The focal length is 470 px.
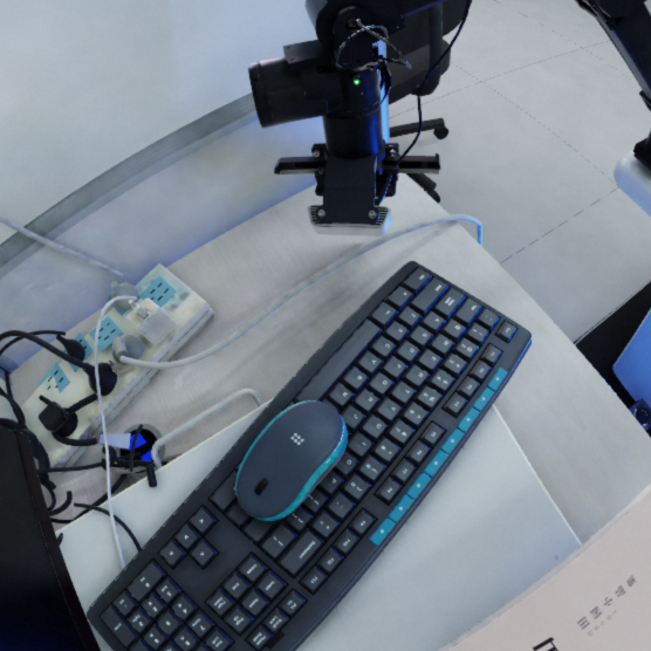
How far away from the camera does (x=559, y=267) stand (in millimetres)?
1362

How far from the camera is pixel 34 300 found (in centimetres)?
49.3

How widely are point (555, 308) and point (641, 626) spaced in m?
1.21

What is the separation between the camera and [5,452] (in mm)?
291

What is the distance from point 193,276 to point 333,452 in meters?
0.33

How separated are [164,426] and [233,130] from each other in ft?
1.09

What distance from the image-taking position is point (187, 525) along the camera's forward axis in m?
0.34

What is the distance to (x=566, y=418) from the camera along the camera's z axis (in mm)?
428

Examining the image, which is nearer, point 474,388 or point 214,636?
point 214,636

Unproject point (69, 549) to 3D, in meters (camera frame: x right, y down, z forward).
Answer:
(-0.245, 0.210, 0.366)

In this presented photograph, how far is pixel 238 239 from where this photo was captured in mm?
589

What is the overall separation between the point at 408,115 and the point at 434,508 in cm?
177.0

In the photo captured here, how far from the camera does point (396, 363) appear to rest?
1.291 feet

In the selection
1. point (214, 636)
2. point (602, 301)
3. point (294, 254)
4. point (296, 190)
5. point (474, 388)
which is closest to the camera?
point (214, 636)

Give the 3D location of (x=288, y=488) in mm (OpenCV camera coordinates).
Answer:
(-27, 117, 323)

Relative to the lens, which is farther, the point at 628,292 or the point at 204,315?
the point at 628,292

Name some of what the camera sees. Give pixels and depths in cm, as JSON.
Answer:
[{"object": "black keyboard", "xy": [233, 594], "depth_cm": 31.1}]

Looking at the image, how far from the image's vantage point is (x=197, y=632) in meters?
0.30
